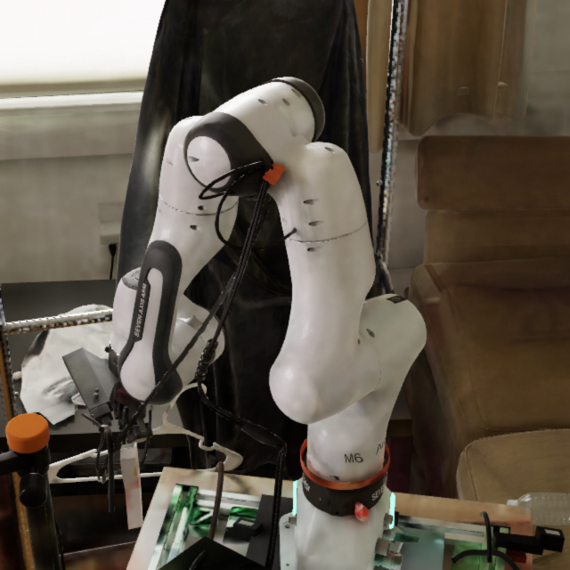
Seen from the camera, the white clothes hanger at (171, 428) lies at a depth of 2.1 m.
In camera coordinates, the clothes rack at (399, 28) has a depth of 2.0 m.
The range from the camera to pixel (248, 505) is 2.0 m.
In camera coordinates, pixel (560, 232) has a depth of 3.2 m.
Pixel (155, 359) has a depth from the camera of 1.8 m.
